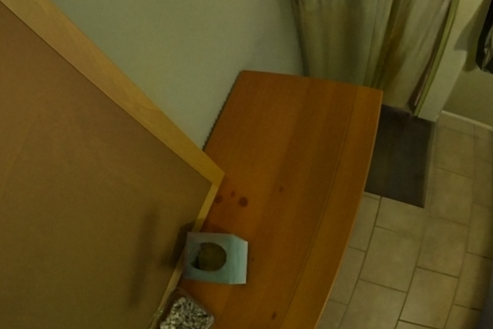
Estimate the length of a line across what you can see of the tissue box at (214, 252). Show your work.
True span: about 11.0 cm
Edges: (213, 282), (216, 233)
Span in the image = sqrt((216 - 213)^2 + (282 - 233)^2) = 49 px
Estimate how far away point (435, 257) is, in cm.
119.5
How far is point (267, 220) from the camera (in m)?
0.713
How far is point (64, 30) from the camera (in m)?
0.297
